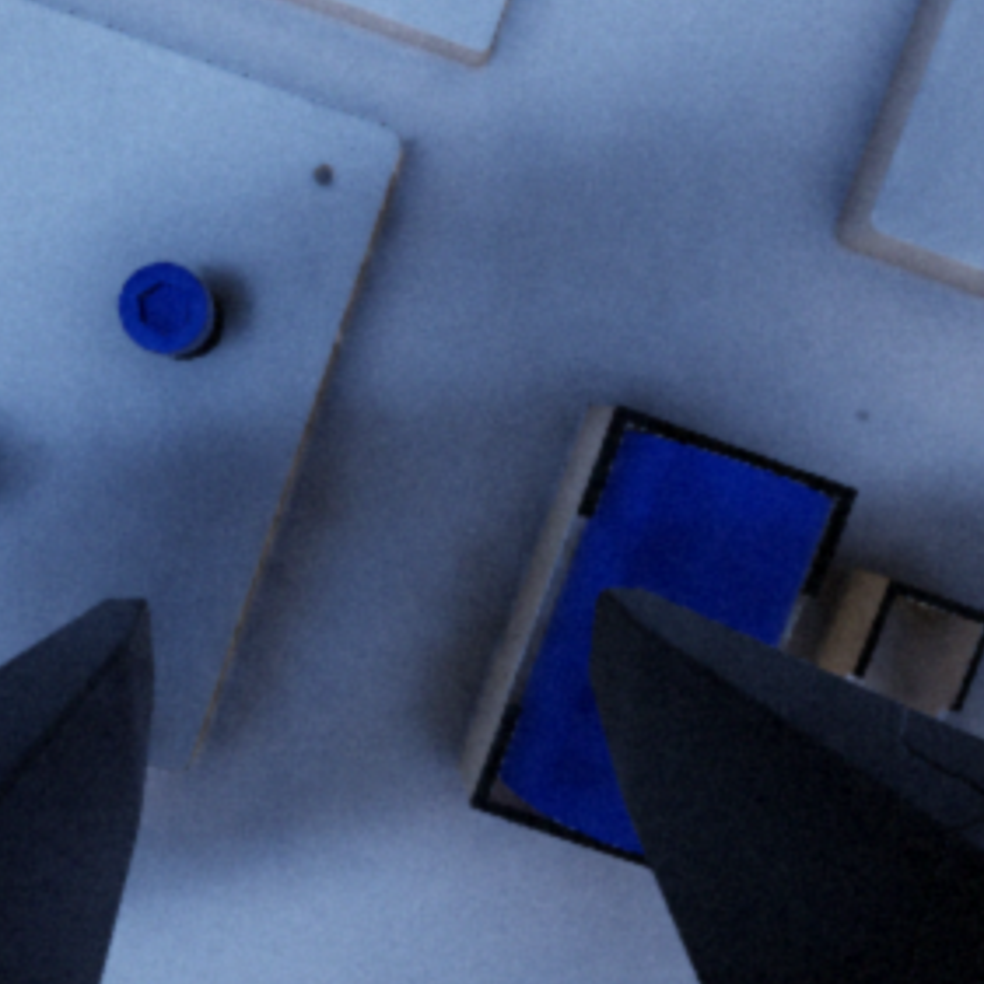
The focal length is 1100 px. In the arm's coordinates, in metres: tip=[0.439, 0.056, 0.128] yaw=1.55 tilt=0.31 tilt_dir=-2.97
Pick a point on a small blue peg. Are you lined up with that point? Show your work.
Small blue peg: at (173, 299)
Where the gripper would land: (364, 551)
Error right in the picture ≈ -0.028 m
Error up in the picture ≈ 0.040 m
Picture right, in the arm's axes = (cos(yaw), sin(yaw)) = (cos(1.55), sin(1.55)) = (0.021, 1.000)
Picture up, in the arm's axes = (-sin(yaw), cos(yaw)) = (-1.000, 0.021)
Move = error right * picture right + error up * picture up = -0.028 * (0.021, 1.000) + 0.040 * (-1.000, 0.021) = (-0.041, -0.027) m
Target = tip + move = (0.439, 0.056) + (-0.041, -0.027) = (0.398, 0.029) m
Length of the move = sqrt((-0.041)^2 + (-0.027)^2) = 0.049 m
Lined up (within 0.02 m)? 0.049 >= 0.02, so no
